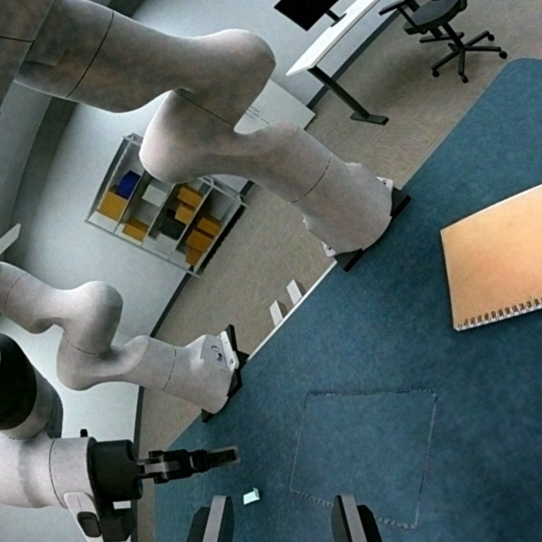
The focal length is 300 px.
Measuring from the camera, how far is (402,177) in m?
1.64

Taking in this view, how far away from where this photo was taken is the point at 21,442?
0.725 feet

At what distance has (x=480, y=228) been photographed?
1.043 feet

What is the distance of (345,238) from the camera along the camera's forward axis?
492mm

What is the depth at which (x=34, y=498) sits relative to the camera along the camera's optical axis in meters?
0.19

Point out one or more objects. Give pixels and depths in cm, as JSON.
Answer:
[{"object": "tan notebook", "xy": [506, 279], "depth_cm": 26.3}]

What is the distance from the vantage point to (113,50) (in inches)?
8.27

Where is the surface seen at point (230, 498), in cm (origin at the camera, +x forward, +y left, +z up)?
(9.5, 1.7, -8.9)

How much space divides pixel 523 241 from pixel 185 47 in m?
0.44

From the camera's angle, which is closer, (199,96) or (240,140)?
(199,96)

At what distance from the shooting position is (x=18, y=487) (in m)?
0.18

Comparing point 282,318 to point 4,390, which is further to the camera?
point 282,318

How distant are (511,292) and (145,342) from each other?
63.1 cm

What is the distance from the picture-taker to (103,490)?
22.3 cm

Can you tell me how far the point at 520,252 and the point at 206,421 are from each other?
719mm

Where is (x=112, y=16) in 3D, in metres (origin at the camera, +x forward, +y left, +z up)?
(0.197, 0.154, 0.257)

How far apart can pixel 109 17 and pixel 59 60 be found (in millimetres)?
65

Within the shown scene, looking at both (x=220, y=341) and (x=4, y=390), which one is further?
(x=220, y=341)
